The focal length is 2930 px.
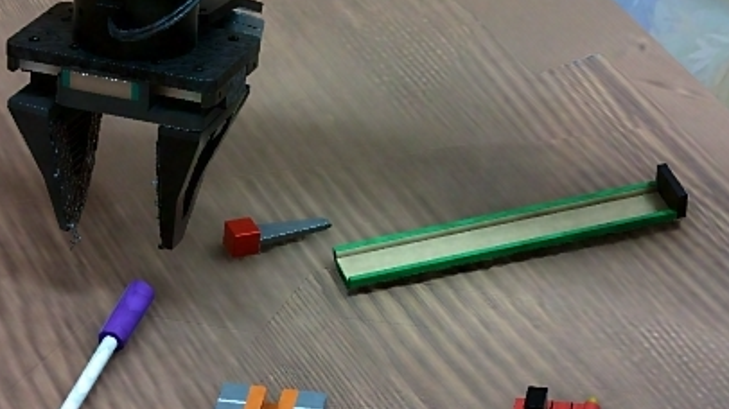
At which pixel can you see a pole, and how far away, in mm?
(110,343), 1378 mm

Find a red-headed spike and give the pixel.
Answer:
(239, 230)

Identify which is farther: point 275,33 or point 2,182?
point 275,33

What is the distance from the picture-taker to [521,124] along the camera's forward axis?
60.39 inches

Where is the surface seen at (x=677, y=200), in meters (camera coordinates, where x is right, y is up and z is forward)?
(0.155, 0.002, 1.451)

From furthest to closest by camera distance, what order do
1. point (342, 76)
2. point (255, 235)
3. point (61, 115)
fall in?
point (342, 76)
point (255, 235)
point (61, 115)

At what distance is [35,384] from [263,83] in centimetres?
26.7

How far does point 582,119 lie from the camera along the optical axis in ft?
5.04

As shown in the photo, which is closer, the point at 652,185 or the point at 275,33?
the point at 652,185

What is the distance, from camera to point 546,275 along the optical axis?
4.698ft

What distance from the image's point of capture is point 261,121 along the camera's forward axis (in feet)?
5.05

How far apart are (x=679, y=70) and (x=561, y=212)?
152mm

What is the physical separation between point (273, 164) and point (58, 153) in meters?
0.18

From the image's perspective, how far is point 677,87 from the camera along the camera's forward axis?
1.56 m

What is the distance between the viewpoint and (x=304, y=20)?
5.299 feet

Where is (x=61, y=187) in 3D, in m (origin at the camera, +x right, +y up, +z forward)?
(-0.141, 0.008, 1.361)

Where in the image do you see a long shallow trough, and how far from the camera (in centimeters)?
(518,225), 145.4 centimeters

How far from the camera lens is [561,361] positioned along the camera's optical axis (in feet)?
4.53

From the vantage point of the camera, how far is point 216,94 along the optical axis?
1307mm
